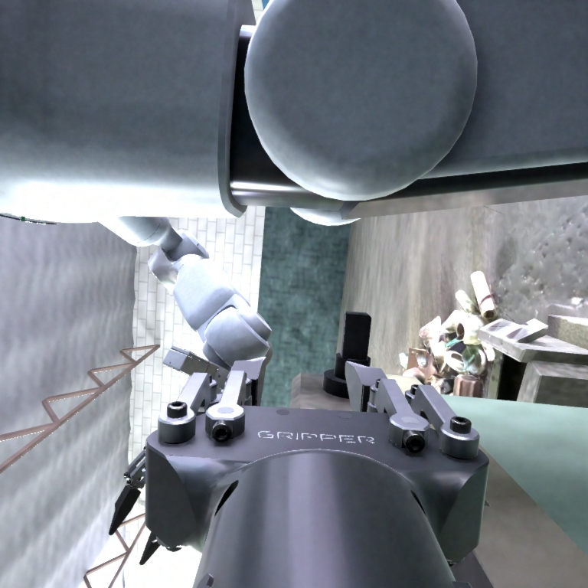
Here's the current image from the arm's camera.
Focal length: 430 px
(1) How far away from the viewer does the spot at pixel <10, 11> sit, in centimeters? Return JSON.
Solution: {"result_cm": 28}
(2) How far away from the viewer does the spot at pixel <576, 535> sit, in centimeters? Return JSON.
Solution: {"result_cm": 32}
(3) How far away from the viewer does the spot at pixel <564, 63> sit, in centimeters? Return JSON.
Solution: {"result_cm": 28}
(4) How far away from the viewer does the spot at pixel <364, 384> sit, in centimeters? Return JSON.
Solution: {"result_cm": 17}
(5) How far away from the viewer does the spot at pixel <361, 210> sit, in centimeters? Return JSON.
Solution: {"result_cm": 38}
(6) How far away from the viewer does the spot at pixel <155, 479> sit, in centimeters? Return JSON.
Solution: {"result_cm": 11}
